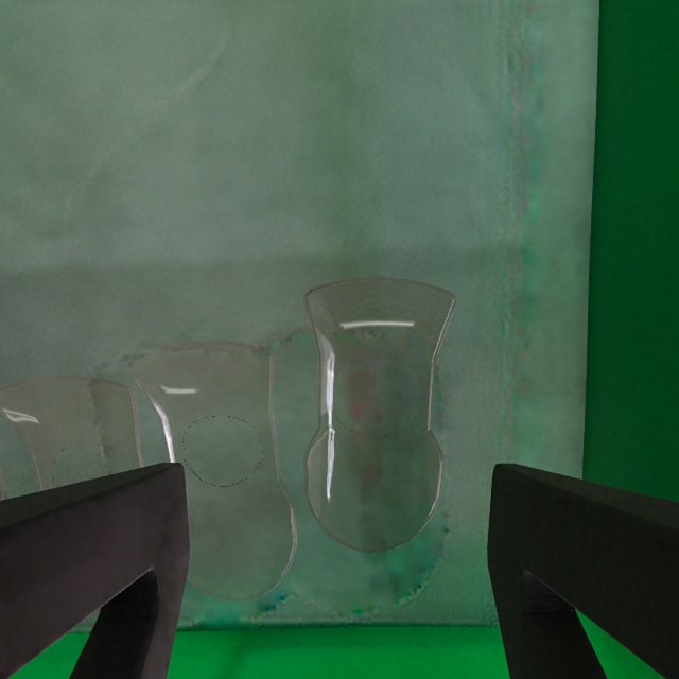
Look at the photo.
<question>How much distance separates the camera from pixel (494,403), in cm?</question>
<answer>About 18.8 centimetres.</answer>
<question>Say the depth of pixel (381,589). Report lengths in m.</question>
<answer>About 0.205 metres.</answer>
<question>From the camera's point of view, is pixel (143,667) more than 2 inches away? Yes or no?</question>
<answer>Yes.</answer>
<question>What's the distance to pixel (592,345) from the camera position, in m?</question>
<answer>About 0.173 metres.</answer>
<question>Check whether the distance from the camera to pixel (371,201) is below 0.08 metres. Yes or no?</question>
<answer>No.</answer>
